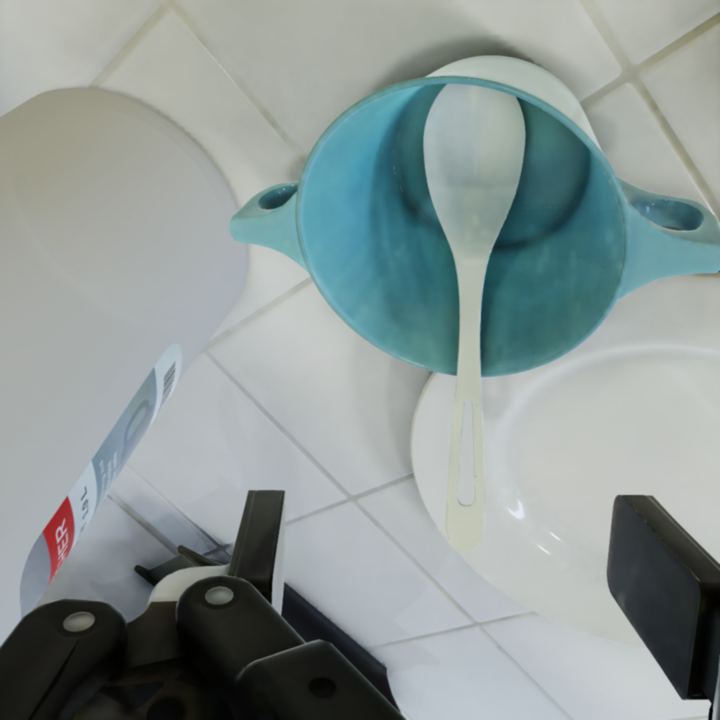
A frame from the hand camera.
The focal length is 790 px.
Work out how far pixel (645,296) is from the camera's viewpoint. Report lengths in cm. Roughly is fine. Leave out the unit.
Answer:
27
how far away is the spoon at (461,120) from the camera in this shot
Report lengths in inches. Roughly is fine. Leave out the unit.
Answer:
10
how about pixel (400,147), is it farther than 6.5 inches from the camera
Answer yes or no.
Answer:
Yes
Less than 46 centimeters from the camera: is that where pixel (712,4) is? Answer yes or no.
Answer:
Yes
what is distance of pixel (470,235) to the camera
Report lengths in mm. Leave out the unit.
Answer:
255
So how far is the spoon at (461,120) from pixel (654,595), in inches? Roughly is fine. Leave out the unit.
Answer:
7
